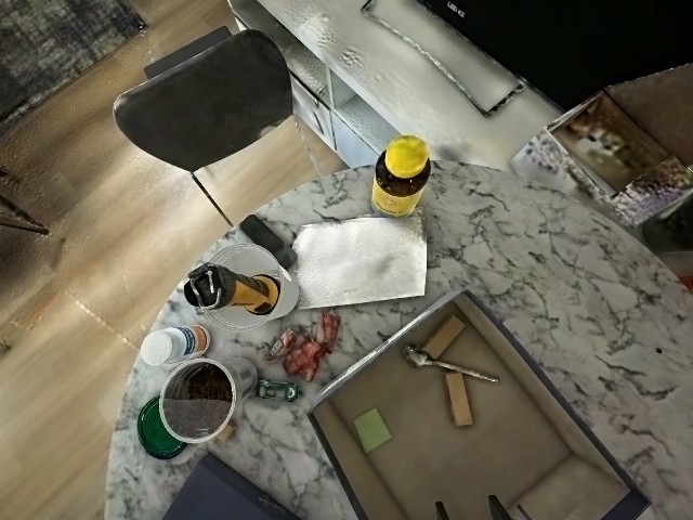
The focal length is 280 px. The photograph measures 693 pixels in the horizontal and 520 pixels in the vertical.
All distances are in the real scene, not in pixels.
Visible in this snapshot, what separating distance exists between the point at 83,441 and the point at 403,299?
1.55 metres

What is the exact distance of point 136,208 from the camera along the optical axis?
1371 mm

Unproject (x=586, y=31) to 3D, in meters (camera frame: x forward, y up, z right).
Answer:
(0.522, 0.426, 0.448)

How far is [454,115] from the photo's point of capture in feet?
2.31

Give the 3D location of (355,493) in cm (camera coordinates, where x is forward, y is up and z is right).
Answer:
(35.2, -29.4, 1.2)

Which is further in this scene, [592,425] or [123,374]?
[123,374]

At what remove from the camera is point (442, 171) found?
534mm

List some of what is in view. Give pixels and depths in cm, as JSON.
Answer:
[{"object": "open box", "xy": [514, 421], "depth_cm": 44.1}, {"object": "dark grey chair", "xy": [226, 96], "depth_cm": 65.8}]

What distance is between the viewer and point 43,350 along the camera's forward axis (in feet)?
4.13

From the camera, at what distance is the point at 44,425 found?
1.20 meters

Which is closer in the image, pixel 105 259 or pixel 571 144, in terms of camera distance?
pixel 571 144

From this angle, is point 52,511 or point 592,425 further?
point 52,511

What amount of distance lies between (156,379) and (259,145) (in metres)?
1.21

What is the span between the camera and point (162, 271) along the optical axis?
1.30 m

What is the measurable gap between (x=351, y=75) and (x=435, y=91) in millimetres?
226

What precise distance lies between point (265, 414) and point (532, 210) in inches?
23.23

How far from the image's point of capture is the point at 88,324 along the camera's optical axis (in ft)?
4.18

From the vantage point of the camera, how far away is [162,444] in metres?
0.46
